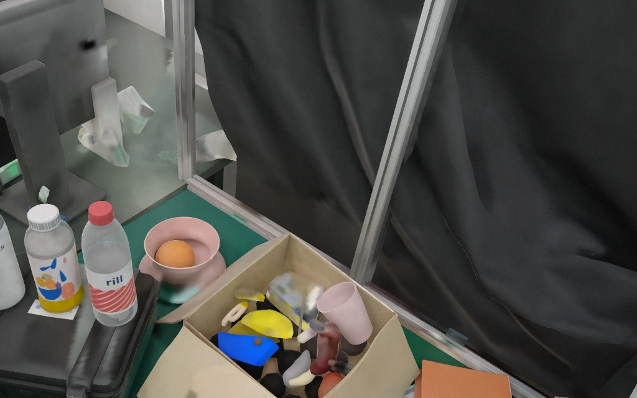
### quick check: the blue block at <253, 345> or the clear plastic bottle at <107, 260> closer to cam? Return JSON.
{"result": "clear plastic bottle"}

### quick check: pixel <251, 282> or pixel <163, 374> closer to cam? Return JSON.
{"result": "pixel <163, 374>"}

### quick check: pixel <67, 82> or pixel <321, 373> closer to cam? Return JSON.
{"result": "pixel <321, 373>"}

